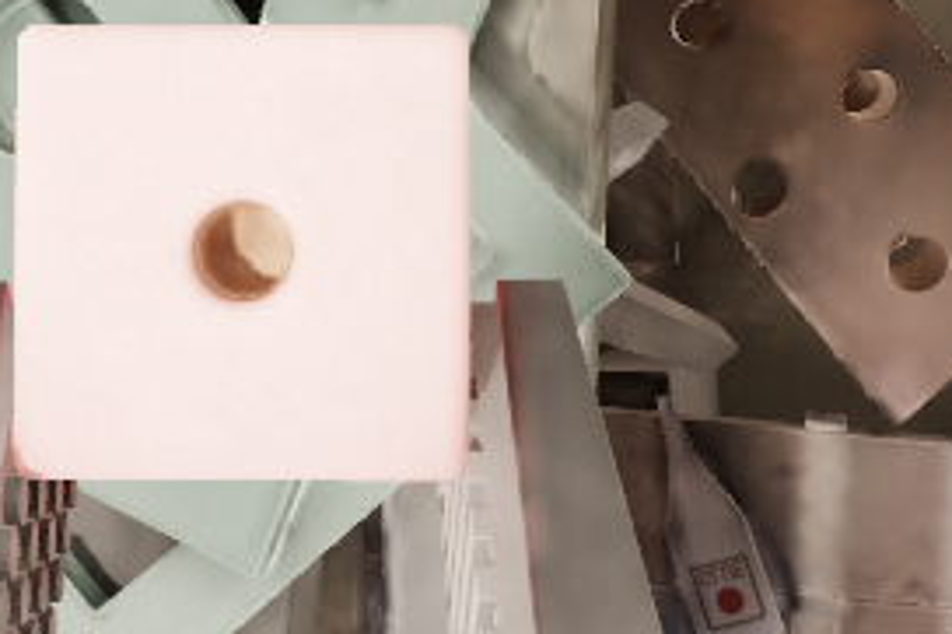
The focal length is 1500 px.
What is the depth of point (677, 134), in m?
0.531
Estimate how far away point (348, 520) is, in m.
0.241
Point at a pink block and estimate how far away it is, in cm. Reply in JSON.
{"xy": [299, 299], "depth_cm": 9.6}
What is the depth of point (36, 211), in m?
0.097
